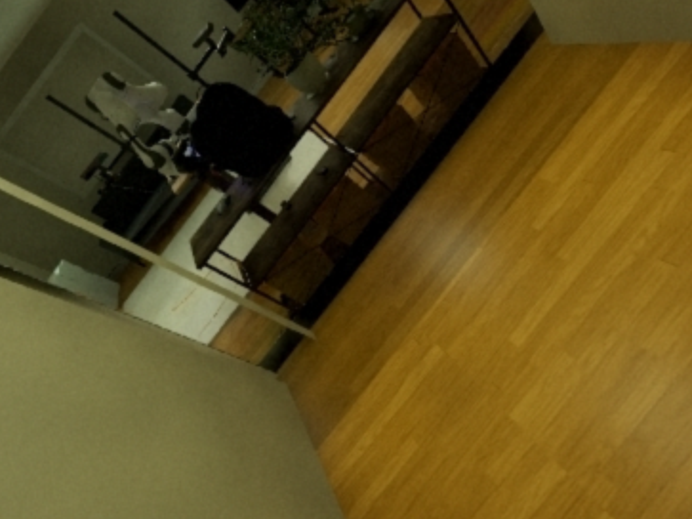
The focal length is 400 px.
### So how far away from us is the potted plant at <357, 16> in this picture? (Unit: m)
1.75 meters

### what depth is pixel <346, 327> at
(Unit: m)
2.16 meters

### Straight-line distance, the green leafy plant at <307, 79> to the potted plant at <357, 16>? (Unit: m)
0.37 meters

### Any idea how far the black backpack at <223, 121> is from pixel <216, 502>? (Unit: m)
1.39 meters

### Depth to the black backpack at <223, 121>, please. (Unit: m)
1.65 meters

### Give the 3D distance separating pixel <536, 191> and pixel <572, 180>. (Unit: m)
0.15 meters

